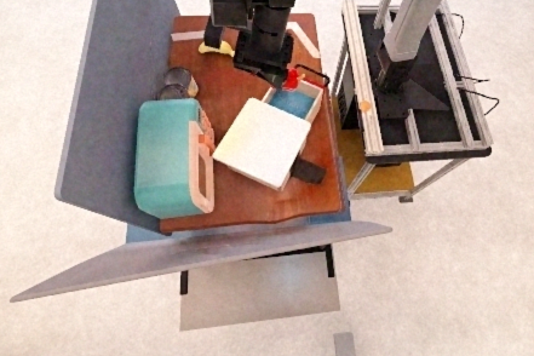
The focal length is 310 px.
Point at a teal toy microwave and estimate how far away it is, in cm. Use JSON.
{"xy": [162, 178], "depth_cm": 53.9}
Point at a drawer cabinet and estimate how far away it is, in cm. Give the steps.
Location: (275, 142)
Edge pixels: (245, 176), (279, 109)
Size in the image = √((279 − 245)² + (176 − 109)²) = 75 px
Real size ≈ 16.6 cm
Depth = focal length × real size / size in the image = 310 × 16.6 / 75 = 68.6 cm
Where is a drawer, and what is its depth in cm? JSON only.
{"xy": [304, 86], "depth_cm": 72.2}
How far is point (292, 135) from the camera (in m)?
0.64
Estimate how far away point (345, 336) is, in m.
1.15
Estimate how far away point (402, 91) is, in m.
0.79
